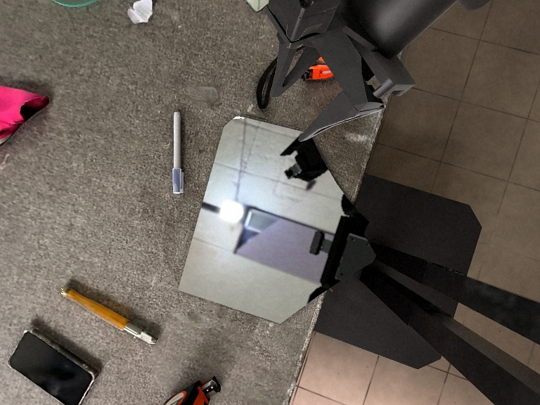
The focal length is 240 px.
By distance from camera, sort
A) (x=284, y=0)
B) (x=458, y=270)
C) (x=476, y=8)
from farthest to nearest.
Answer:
(x=458, y=270) → (x=476, y=8) → (x=284, y=0)

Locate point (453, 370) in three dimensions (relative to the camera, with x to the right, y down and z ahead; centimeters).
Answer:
(81.6, 74.4, 105.7)

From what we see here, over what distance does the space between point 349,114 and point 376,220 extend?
2.518 ft

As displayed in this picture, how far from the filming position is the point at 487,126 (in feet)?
3.57

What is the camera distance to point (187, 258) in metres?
0.39

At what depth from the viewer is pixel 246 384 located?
0.38 m

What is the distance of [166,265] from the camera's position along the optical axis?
0.40m

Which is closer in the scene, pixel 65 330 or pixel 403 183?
pixel 65 330

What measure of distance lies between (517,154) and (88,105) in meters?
1.58

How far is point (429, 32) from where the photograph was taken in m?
1.12

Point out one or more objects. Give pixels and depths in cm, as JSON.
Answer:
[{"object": "marker cap", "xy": [176, 177], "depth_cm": 38.7}, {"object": "black phone", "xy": [39, 369], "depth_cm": 39.4}, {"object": "mirror", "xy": [299, 223], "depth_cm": 37.8}, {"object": "glass cutter", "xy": [74, 296], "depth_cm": 39.4}, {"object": "white paper scrap", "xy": [136, 15], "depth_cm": 41.0}]

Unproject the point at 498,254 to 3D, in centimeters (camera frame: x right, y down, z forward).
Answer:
(102.0, 23.0, 106.2)

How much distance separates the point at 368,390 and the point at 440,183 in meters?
1.00

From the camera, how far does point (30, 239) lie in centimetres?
41.6

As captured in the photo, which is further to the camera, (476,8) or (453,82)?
(453,82)

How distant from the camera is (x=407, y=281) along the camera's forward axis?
2.775 ft

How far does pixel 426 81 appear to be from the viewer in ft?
3.66

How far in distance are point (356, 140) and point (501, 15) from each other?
1.41m
